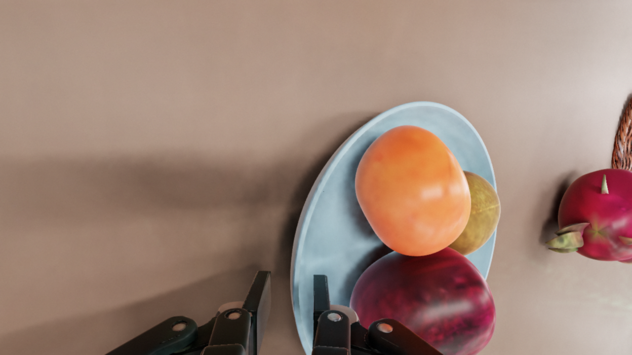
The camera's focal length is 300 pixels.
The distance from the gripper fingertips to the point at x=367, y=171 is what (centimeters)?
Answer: Close to 7.6 cm.
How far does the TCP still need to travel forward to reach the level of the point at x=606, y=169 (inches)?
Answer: About 8.6 in.
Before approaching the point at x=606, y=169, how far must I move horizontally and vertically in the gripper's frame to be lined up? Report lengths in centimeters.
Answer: Move 37.7 cm to the right and 4.5 cm up.
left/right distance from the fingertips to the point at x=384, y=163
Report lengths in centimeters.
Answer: Roughly 4.7 cm to the right.
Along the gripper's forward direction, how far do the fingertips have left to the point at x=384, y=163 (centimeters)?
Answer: Roughly 0.6 cm ahead of the tips.
